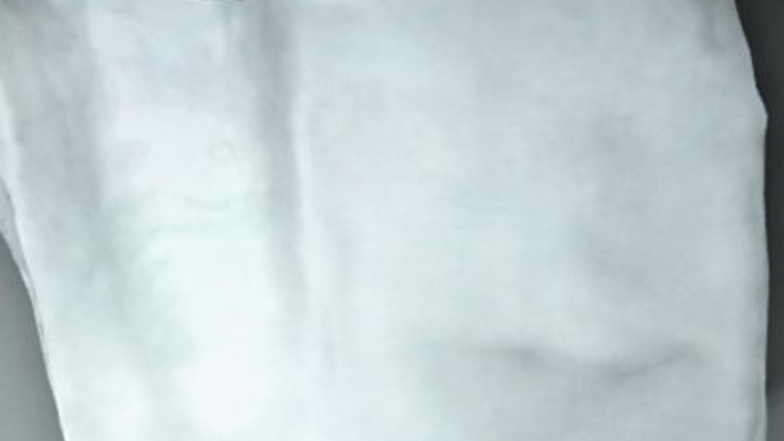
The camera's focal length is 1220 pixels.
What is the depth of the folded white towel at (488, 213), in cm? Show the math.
Physical span: about 18.4 cm
Endpoints: (28, 289), (763, 169)
Apparent span = sqrt((763 - 28)^2 + (289 - 169)^2) = 745 px
Depth = focal length * physical span / apparent span = 1220 * 18.4 / 745 = 30.1 cm
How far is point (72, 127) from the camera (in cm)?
28.9
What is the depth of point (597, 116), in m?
0.290
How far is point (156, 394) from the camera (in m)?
0.321
